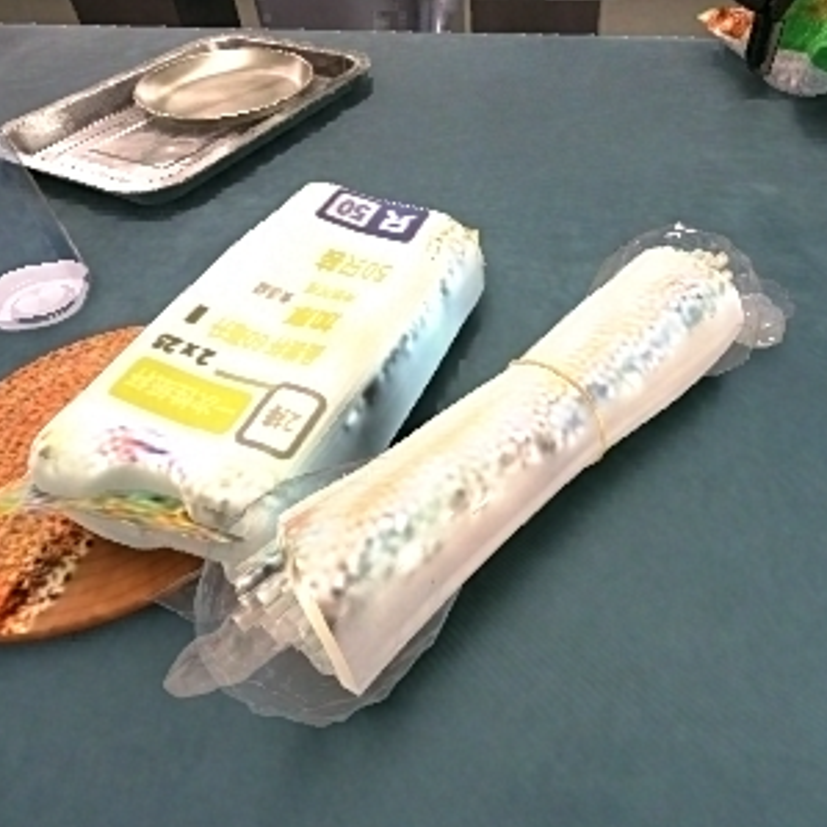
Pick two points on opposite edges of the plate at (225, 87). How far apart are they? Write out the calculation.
Physical span: about 13.0 cm
Edge pixels: (132, 88), (303, 88)
Apparent span = 303 - 132 = 171 px
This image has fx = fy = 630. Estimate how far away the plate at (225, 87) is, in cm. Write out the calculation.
Distance from the camera = focal length * physical span / apparent span = 630 * 13.0 / 171 = 47.9 cm
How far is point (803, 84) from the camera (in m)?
0.446
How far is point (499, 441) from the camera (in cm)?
18.9
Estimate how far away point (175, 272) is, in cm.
35.0
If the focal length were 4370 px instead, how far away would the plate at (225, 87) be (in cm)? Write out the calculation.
Distance from the camera = focal length * physical span / apparent span = 4370 * 13.0 / 171 = 332.2 cm
